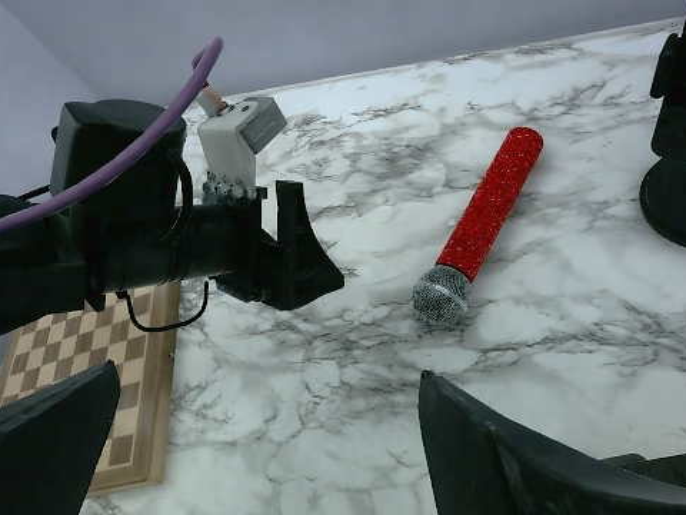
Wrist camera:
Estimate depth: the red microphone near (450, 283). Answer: 48.1 cm.
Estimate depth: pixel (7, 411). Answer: 9.6 cm.
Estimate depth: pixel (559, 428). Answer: 43.1 cm.
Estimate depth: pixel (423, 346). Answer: 51.0 cm.
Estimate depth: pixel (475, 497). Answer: 10.4 cm.
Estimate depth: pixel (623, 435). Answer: 41.2 cm.
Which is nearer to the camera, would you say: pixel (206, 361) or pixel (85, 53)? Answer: Pixel (206, 361).
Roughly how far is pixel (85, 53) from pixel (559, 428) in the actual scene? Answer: 89.9 cm.
